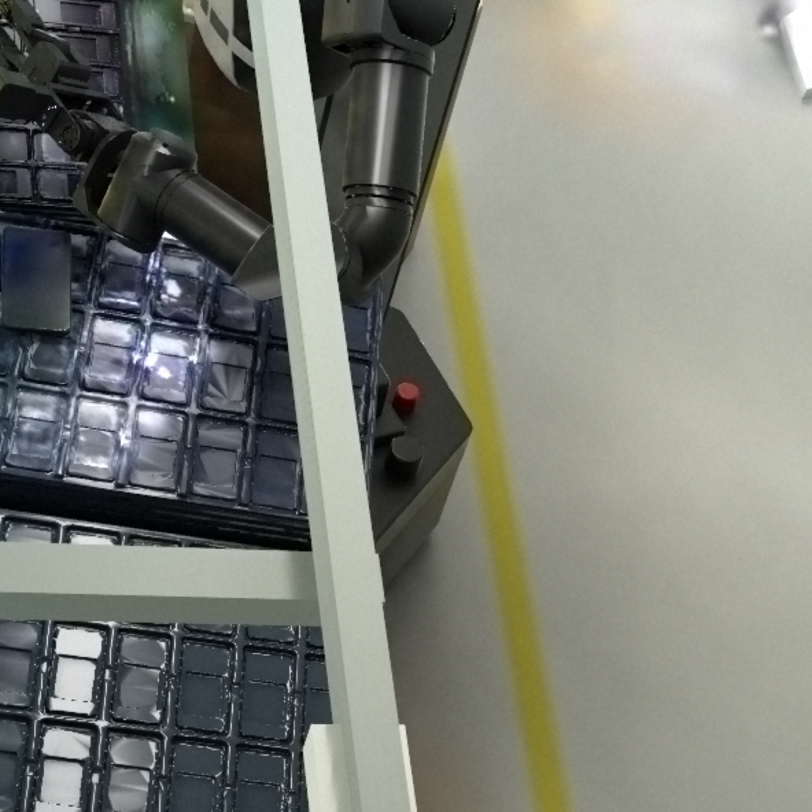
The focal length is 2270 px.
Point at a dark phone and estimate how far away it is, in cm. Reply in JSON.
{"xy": [37, 264], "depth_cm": 262.3}
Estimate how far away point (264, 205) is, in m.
3.733
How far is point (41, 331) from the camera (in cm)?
256.9
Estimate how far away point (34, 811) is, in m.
2.271
